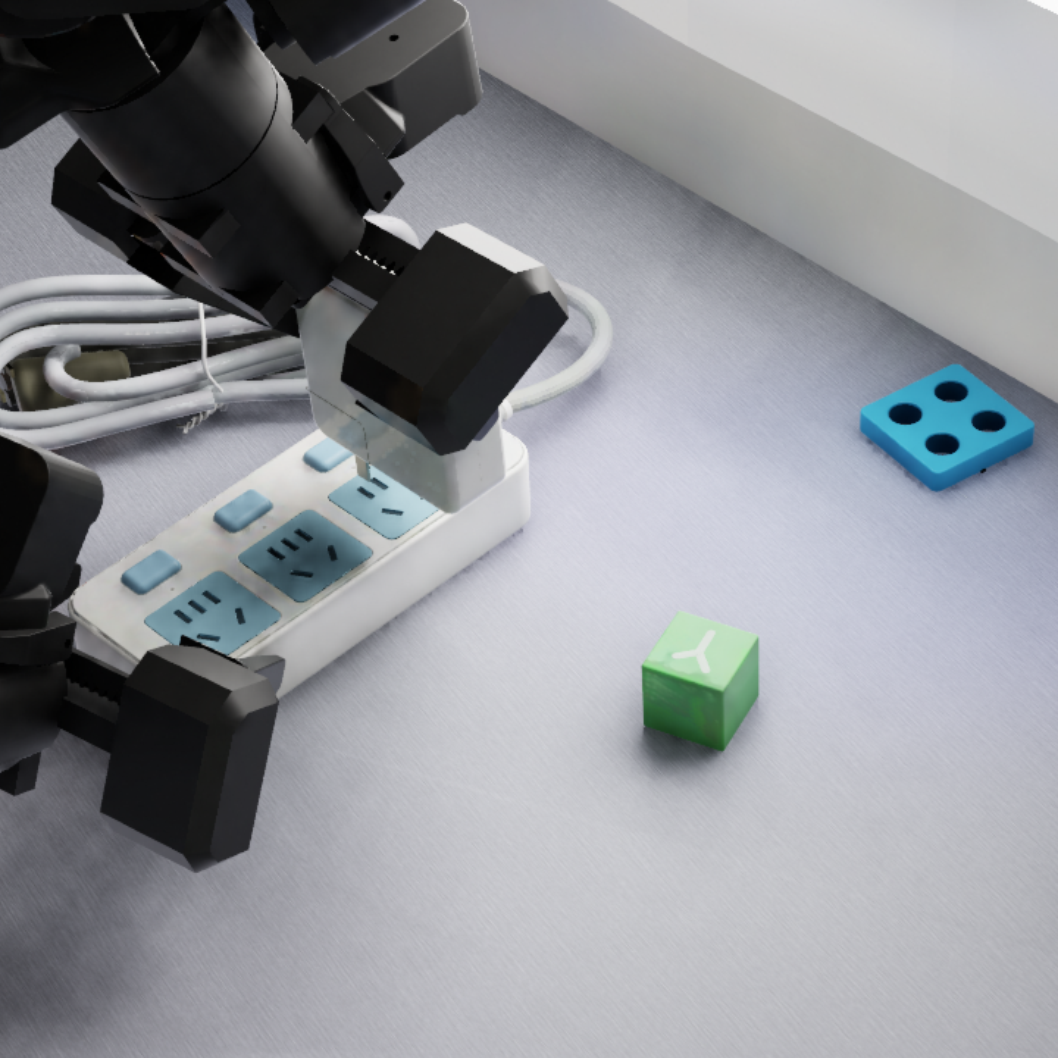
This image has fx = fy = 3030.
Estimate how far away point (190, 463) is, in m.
1.134
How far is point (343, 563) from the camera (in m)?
1.037
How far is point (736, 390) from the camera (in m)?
1.128
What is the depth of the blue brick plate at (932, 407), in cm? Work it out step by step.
True size ≈ 4.7 cm
Opposite edges: (889, 455), (1003, 398)
Size in the image = √((1003 − 889)² + (455 − 398)²) = 127 px
Depth = focal length × true size ÷ size in the image = 3030 × 4.7 ÷ 127 = 112.1 cm
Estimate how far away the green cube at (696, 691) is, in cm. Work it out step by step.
True size ≈ 4.0 cm
Opposite edges: (681, 737), (719, 623)
Size in the image = √((719 − 681)² + (737 − 623)²) = 120 px
Depth = focal length × true size ÷ size in the image = 3030 × 4.0 ÷ 120 = 101.0 cm
